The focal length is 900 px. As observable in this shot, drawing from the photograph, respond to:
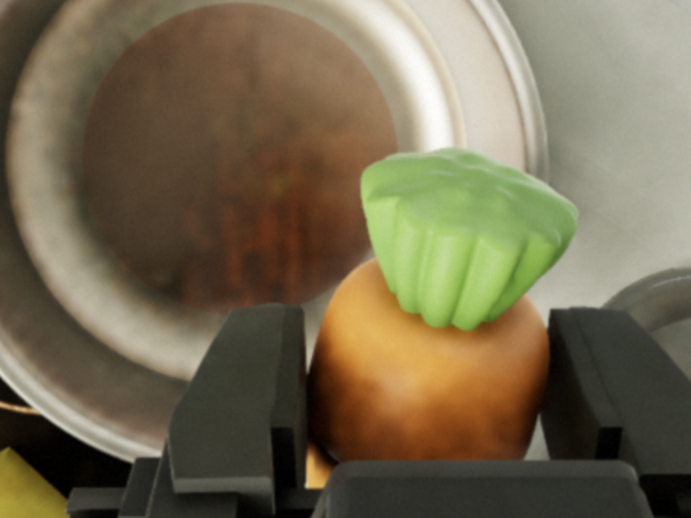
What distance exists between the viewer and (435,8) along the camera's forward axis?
0.199m

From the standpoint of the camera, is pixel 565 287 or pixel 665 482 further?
pixel 565 287

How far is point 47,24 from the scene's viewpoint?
20.6 cm

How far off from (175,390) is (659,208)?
13.9 centimetres

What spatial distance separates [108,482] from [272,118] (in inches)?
4.11

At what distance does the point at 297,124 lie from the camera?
0.742 feet

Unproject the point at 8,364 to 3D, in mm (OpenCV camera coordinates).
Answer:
(-65, 20, 177)

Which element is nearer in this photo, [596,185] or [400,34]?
[400,34]

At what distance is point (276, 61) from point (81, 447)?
112mm

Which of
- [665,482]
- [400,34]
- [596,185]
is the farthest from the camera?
[596,185]

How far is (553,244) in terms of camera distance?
12.3 centimetres

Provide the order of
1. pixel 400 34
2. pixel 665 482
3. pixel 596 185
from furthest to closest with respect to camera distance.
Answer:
pixel 596 185, pixel 400 34, pixel 665 482

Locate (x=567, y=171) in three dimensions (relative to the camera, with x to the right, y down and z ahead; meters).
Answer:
(0.060, -0.024, 0.243)

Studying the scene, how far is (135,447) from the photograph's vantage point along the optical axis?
0.603 ft

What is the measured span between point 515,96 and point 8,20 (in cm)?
10.1

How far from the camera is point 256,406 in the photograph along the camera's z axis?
0.121 m

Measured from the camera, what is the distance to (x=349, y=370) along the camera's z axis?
0.436 feet

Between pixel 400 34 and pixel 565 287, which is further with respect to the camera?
pixel 565 287

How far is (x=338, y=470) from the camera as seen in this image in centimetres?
8.3

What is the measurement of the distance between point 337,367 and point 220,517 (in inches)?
1.40

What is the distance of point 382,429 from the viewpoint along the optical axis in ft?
0.432

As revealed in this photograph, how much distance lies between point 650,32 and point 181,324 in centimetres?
14.6

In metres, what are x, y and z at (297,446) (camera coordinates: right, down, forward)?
(-0.007, 0.026, 0.124)
